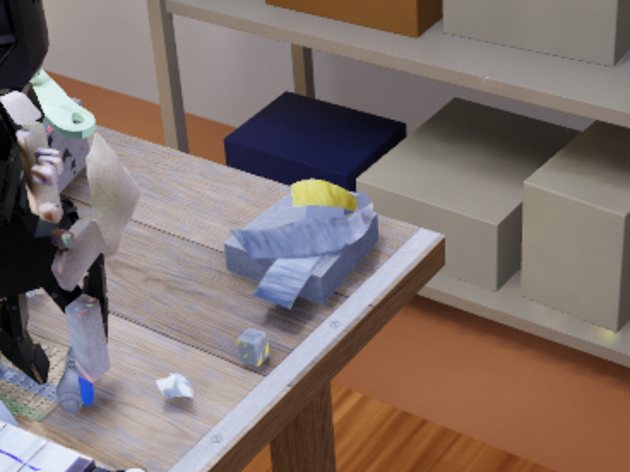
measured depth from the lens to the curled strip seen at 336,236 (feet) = 3.8
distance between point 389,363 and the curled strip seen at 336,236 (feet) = 4.4
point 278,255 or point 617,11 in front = point 278,255
